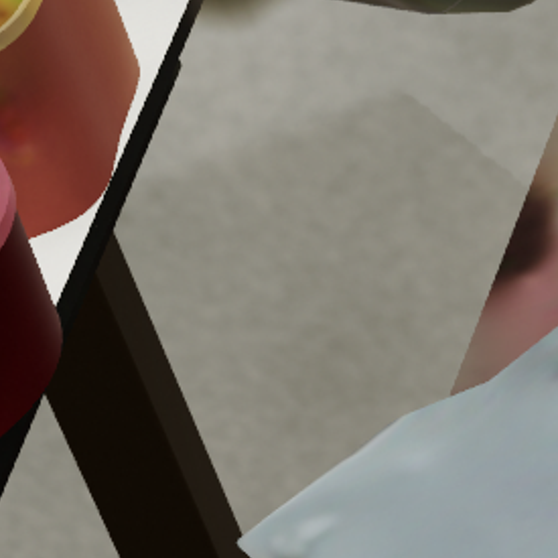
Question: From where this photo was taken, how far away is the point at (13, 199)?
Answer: 67.6 centimetres

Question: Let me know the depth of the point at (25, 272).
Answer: 67.4 centimetres

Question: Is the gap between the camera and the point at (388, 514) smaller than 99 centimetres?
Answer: yes

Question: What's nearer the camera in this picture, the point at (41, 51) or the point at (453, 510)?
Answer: the point at (453, 510)

